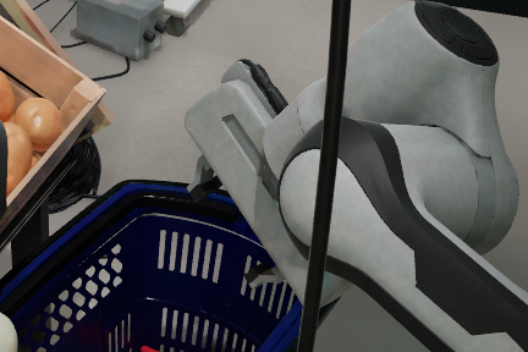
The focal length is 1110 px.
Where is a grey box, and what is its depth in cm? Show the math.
Location: (111, 23)
Edge pixels: (77, 4), (162, 35)
Size in pixels = √((162 - 77)² + (35 - 4)²) = 90 px
Real size ≈ 19.8 cm
Distance from the camera = focal length · real size / size in pixels = 1110 · 19.8 / 90 = 244.2 cm
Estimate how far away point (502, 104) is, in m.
2.305
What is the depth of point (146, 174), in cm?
207.3
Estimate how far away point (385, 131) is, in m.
0.716
